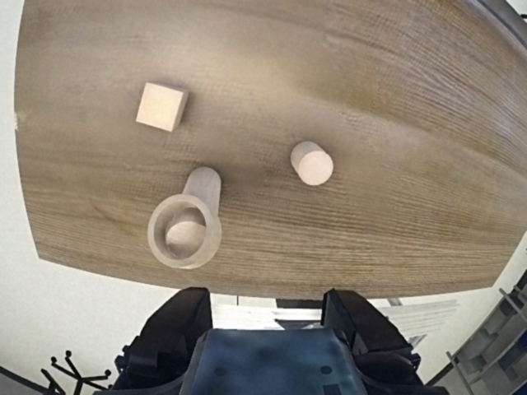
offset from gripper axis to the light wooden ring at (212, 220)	3 cm left, 4 cm up
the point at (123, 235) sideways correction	15 cm left
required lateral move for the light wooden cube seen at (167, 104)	left
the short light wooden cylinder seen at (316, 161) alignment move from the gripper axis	4 cm right, 6 cm up
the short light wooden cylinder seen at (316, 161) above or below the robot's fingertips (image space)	above
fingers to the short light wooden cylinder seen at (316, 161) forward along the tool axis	10 cm
